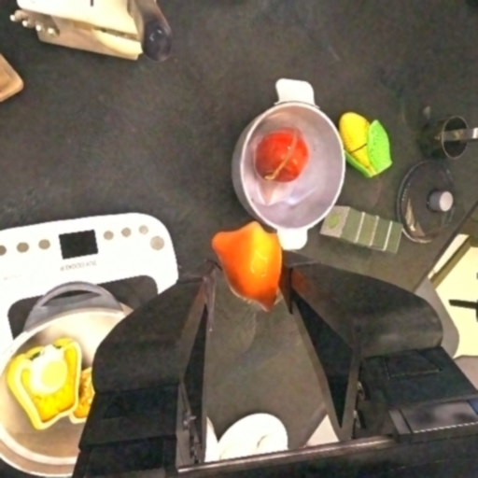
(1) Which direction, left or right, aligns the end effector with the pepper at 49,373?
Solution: left
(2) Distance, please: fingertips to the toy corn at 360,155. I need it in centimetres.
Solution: 27.6cm
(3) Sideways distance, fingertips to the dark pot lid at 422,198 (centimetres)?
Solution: right: 27.1cm
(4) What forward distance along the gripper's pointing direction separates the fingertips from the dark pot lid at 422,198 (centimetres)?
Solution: 25.4cm
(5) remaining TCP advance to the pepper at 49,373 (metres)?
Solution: 0.037m
